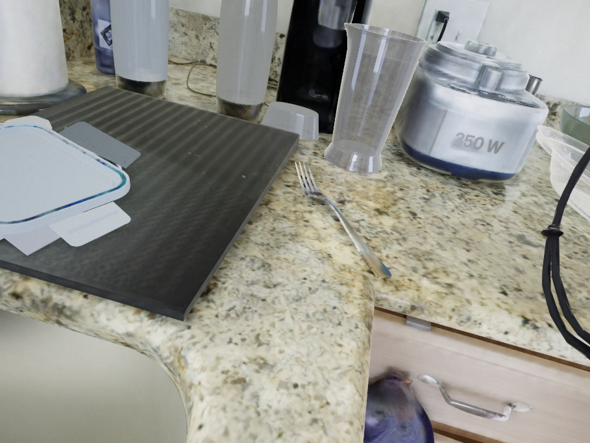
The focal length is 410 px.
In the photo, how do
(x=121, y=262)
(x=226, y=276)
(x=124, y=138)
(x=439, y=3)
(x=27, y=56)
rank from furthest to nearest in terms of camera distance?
(x=439, y=3)
(x=27, y=56)
(x=124, y=138)
(x=226, y=276)
(x=121, y=262)

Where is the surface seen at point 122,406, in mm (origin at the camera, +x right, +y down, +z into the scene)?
(-143, 154, 338)

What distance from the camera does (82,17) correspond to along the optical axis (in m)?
0.801

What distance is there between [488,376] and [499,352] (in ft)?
0.099

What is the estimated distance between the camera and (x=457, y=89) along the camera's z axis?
56.8 cm

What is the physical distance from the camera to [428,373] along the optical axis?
44.6 centimetres

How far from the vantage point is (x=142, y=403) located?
327 mm

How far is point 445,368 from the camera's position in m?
0.437

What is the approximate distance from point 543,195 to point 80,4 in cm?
89.5

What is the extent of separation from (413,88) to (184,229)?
44.5 centimetres

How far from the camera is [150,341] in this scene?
293 millimetres

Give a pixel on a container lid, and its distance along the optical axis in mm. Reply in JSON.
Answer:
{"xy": [45, 190], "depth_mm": 364}

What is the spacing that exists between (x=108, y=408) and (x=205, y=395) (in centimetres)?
14.3

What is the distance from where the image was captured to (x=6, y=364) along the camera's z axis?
13.55 inches

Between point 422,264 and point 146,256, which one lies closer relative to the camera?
point 146,256

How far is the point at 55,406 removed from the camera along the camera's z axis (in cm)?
35.7

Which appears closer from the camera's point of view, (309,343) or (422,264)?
(309,343)

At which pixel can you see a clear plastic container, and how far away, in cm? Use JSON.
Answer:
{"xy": [369, 91], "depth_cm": 52.4}

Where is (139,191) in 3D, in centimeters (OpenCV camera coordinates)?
(-15.6, -3.0, 41.3)
